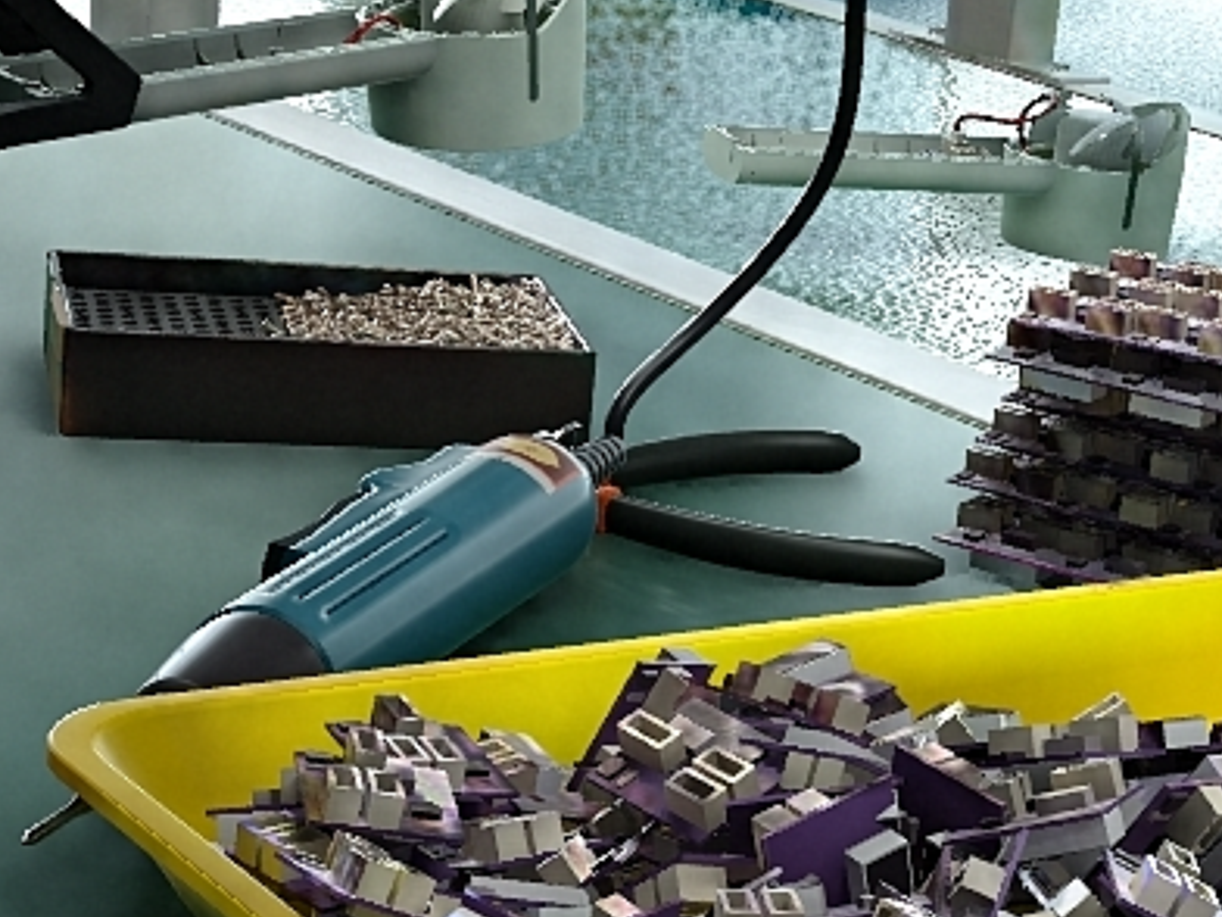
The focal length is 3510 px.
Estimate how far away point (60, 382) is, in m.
0.876
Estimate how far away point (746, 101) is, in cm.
146.8
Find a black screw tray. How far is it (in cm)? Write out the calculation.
Pixel: (110, 316)
Edge pixels: (43, 342), (594, 371)
Apparent size = sqrt((594 - 43)^2 + (371 - 342)^2) = 552 px
Actual size ≈ 13.7 cm
Depth = focal length * actual size / apparent size = 3510 * 13.7 / 552 = 87.1 cm
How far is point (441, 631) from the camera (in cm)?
72.4
